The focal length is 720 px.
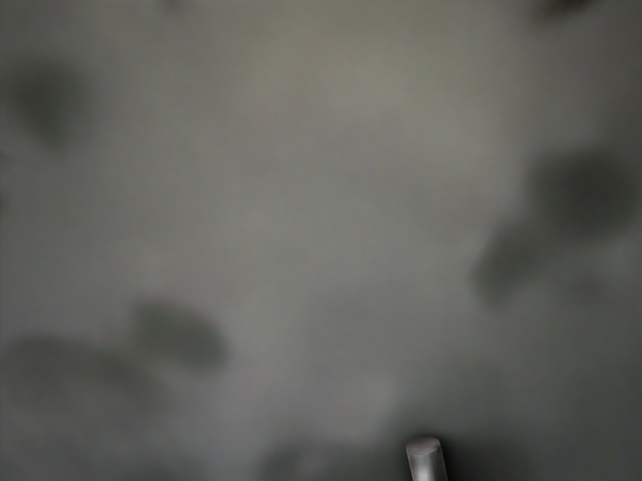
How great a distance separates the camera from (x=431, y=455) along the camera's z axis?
10.7 centimetres

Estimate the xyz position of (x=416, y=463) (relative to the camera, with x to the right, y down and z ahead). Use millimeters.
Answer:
(14, 34, 108)

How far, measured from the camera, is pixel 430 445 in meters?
0.109

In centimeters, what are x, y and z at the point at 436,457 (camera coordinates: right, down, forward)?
(1.7, 3.3, 10.7)

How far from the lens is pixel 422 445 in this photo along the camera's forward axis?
0.109m

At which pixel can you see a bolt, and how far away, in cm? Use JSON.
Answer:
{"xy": [428, 455], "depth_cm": 10.7}

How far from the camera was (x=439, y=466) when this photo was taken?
108 mm

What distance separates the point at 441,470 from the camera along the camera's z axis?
0.108 m

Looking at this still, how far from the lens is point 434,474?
0.108 m

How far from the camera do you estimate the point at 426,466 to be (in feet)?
0.352

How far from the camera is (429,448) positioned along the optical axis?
0.108m
